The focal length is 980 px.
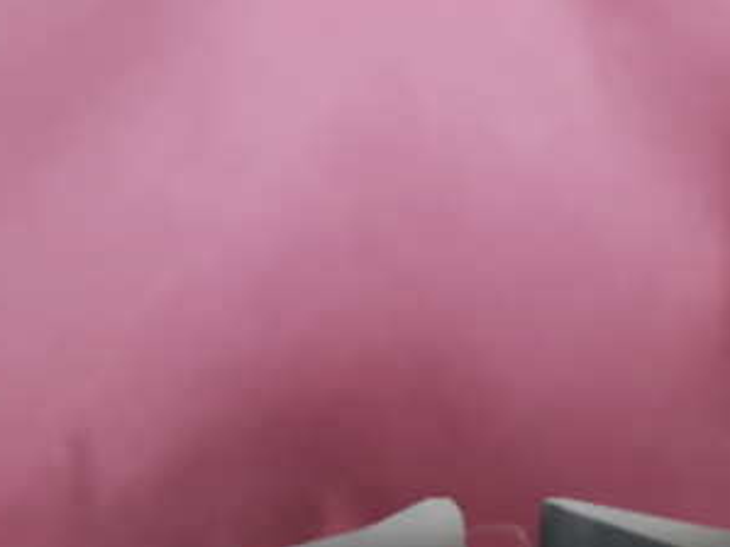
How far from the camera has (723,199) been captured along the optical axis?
0.397ft

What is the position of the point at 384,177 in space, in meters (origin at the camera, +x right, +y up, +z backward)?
(0.002, 0.012, -0.120)

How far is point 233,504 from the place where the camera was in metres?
0.111

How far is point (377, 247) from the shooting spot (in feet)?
0.385

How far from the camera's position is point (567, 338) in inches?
4.54

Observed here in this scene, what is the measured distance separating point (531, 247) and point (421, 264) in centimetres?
1.3

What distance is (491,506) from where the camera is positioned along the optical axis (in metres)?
0.110

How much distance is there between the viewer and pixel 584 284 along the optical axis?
0.382ft

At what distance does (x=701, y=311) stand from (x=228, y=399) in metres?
0.057

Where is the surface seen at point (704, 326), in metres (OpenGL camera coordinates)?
(0.040, -0.006, -0.116)

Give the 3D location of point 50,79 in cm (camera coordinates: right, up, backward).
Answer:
(-4.0, 2.5, -12.6)

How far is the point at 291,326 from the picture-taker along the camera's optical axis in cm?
11.4

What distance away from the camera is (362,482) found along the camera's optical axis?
112 mm

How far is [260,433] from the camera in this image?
0.371 feet

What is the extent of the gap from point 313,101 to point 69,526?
0.186 ft

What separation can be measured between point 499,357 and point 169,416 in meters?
0.038

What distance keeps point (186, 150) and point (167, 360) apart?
2.6 cm
